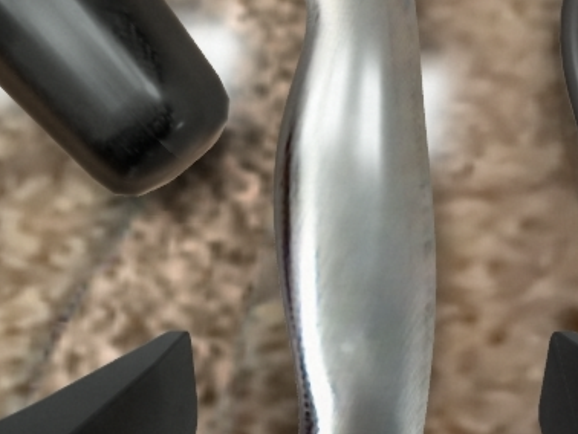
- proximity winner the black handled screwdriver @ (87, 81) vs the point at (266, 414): black handled screwdriver @ (87, 81)
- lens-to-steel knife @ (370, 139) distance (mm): 117
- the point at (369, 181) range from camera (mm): 117
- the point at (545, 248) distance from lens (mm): 125
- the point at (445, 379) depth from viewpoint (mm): 126
